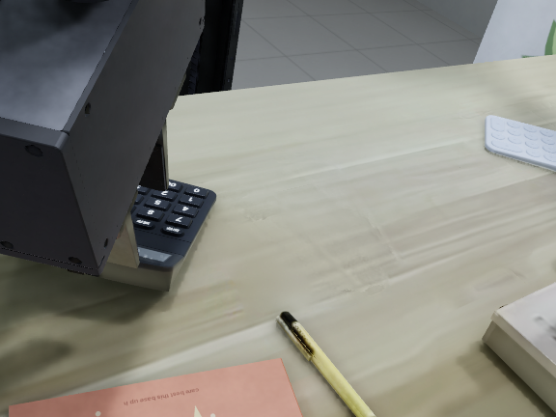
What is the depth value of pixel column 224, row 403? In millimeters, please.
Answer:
341
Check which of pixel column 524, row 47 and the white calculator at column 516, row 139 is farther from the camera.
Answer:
pixel column 524, row 47
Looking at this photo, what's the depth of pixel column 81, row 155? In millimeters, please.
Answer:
189
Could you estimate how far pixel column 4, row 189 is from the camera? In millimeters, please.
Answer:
197
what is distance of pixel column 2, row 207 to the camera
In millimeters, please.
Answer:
207
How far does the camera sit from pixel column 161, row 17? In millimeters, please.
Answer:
241
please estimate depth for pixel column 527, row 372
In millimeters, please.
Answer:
398
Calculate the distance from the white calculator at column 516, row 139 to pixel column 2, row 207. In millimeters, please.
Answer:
594
